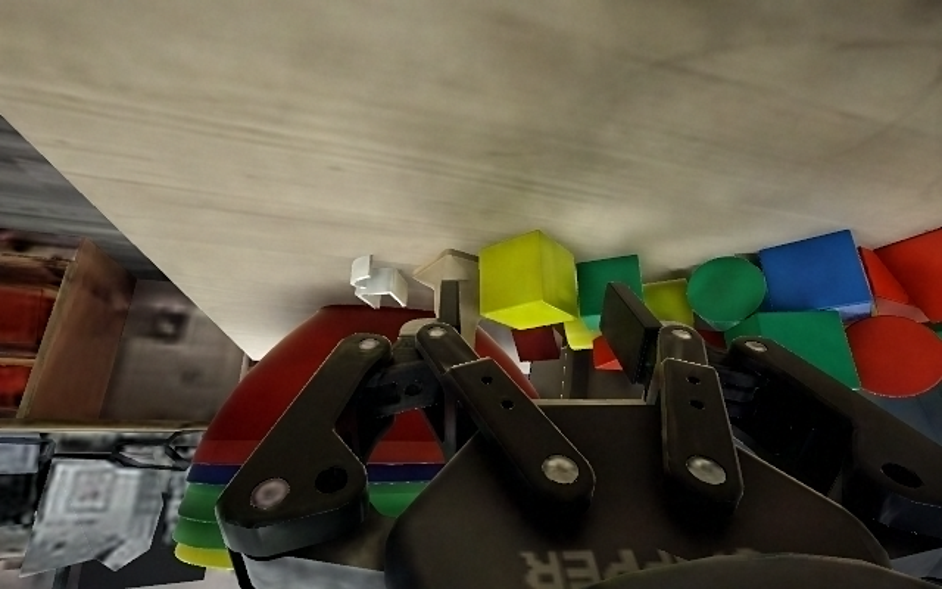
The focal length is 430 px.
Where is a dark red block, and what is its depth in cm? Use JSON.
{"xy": [532, 345], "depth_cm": 30.4}
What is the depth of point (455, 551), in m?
0.066
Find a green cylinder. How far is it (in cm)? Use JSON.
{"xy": [729, 290], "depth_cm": 18.0}
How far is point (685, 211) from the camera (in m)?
0.151
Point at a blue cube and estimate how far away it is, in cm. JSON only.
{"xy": [792, 287], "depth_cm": 16.8}
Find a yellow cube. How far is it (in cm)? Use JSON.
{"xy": [545, 292], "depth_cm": 15.5}
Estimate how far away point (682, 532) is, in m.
0.070
